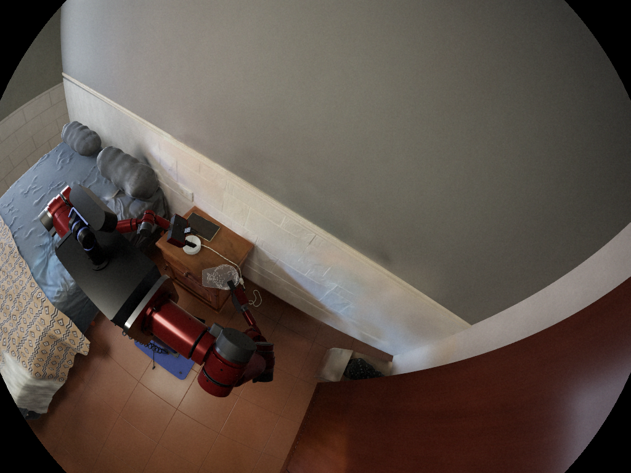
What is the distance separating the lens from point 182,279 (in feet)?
4.30

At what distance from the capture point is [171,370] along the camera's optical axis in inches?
44.41

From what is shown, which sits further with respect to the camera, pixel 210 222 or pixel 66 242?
pixel 210 222

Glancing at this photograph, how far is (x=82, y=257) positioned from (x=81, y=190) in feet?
0.64

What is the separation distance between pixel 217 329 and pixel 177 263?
787 mm

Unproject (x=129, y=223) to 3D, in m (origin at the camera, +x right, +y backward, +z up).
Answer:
(-0.821, -0.817, 0.058)

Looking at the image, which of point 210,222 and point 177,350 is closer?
point 177,350

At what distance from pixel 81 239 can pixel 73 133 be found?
1744 millimetres

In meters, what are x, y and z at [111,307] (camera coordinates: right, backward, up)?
(-0.458, -0.376, -0.159)

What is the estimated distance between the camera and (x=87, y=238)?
12.66 inches

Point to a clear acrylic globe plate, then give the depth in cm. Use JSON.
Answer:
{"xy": [215, 277], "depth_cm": 111.8}

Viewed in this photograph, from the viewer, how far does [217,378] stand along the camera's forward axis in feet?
1.52

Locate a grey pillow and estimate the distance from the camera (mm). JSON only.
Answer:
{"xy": [114, 169], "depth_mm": 1031}

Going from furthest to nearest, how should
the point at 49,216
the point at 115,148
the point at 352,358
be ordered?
the point at 352,358 → the point at 115,148 → the point at 49,216

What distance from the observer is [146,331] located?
447mm

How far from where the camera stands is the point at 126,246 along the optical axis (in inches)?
18.27

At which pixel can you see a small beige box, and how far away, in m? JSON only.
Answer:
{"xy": [340, 360], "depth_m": 1.488}

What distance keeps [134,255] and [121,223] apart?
550 millimetres

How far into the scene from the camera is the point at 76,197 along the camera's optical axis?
1.023 feet

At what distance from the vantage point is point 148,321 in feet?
1.49
